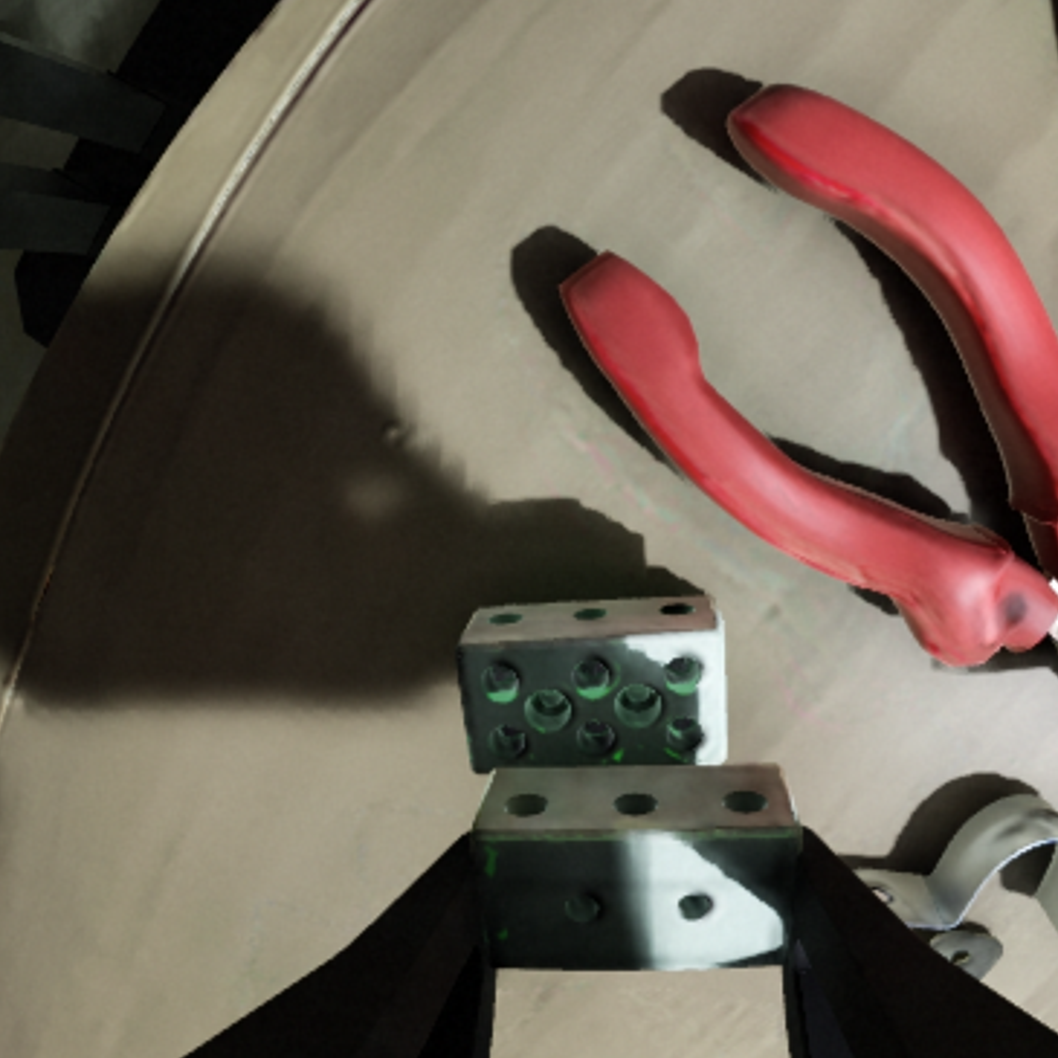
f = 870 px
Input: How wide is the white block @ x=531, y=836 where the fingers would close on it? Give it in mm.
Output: 25 millimetres
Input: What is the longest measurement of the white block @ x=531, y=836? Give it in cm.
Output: 3.6 centimetres
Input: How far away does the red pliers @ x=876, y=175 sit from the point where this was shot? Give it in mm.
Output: 106 millimetres
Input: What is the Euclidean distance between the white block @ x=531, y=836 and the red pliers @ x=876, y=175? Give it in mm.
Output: 98 millimetres
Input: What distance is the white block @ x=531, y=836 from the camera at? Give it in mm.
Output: 94 millimetres
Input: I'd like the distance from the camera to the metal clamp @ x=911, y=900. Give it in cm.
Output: 16.1 centimetres
